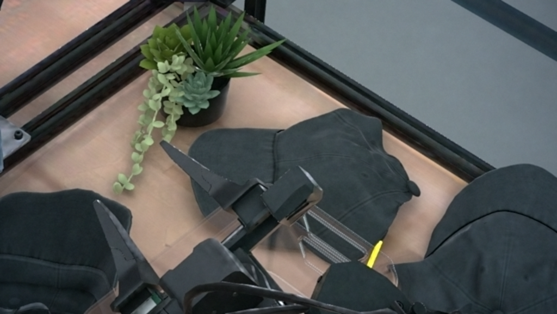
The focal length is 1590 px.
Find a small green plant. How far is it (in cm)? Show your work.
Position in the image: (193, 86)
Endpoints: (143, 59), (209, 124)
Apparent size = √((209 - 143)² + (124 - 59)²) = 93 px
Real size ≈ 9.6 cm
Distance = focal length × real size / apparent size = 1590 × 9.6 / 93 = 164.1 cm
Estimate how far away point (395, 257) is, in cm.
153.4
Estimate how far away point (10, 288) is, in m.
1.460
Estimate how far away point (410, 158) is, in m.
1.628
